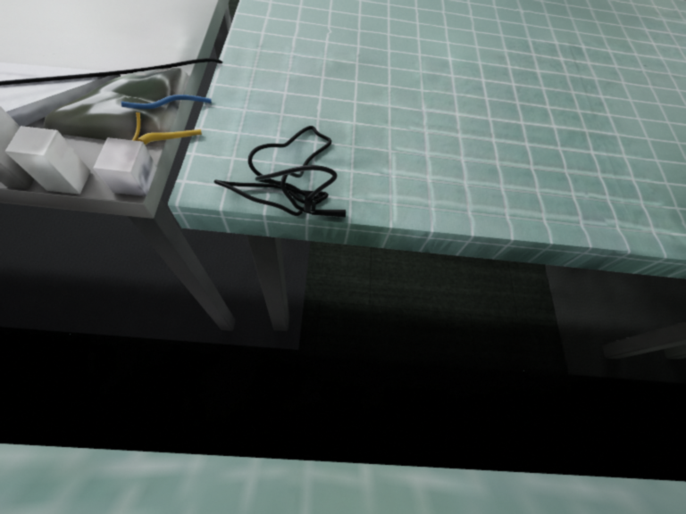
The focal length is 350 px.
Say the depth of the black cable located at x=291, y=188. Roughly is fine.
Roughly 40 cm from the viewpoint.
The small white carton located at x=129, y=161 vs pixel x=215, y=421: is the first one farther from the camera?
No
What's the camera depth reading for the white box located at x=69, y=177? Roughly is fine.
Its depth is about 36 cm.
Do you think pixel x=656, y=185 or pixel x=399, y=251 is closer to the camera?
Pixel x=656, y=185 is nearer.
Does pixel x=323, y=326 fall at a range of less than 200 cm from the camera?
Yes
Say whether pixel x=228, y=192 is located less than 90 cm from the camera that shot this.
Yes
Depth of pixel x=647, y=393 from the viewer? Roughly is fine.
Depth: 112 cm.
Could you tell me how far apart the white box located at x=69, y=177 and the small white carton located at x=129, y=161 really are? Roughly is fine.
Roughly 7 cm.
